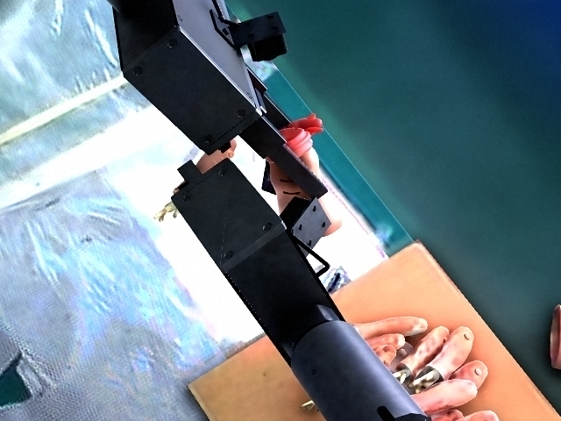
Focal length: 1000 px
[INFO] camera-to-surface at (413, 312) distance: 838 mm
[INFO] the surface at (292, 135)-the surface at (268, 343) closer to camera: The surface at (292, 135)
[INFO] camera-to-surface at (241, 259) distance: 536 mm
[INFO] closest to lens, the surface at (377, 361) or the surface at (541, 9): The surface at (377, 361)
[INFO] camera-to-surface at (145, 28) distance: 580 mm
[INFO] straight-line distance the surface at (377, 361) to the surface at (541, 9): 603 mm
